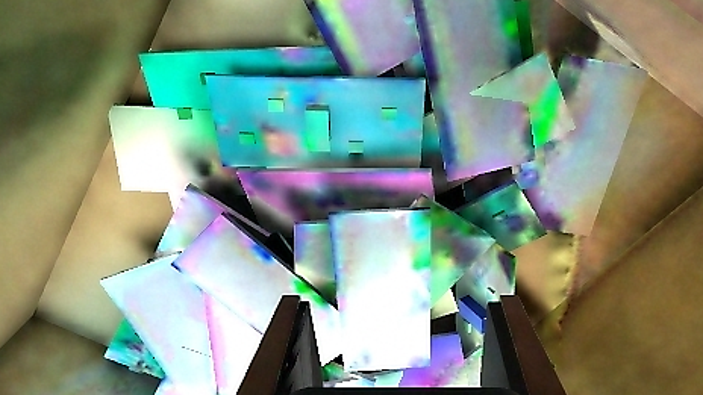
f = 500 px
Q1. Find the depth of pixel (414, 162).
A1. Roughly 14 cm from the viewpoint.

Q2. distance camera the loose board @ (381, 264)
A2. Approximately 14 cm.

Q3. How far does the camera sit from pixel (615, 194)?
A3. 17 cm.

